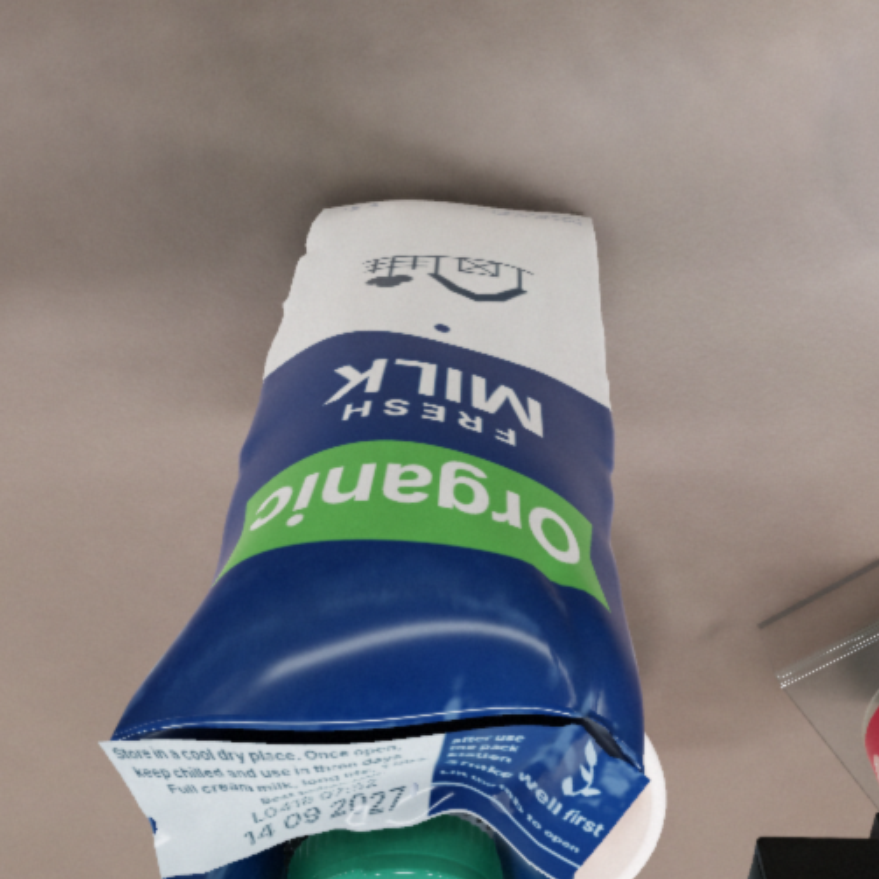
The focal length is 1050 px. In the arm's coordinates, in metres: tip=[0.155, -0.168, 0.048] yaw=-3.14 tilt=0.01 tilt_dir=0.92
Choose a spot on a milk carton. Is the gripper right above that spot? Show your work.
Milk carton: pixel (391, 708)
Where the gripper would land: (385, 656)
Error right in the picture ≈ 0.000 m
Error up in the picture ≈ -0.004 m
Picture right, in the arm's axes = (cos(yaw), sin(yaw)) = (cos(-3.14), sin(-3.14)) = (-1.000, -0.002)
Picture up, in the arm's axes = (-sin(yaw), cos(yaw)) = (0.002, -1.000)
Move = error right * picture right + error up * picture up = 0.000 * (-1.000, -0.002) + (-0.004) * (0.002, -1.000) = (0.000, 0.004) m
Target = tip + move = (0.155, -0.168) + (0.000, 0.004) = (0.155, -0.164) m
Distance to move = sqrt(0.000^2 + 0.004^2) = 0.004 m
Lined up (within 0.02 m)? 0.004 < 0.02, so yes
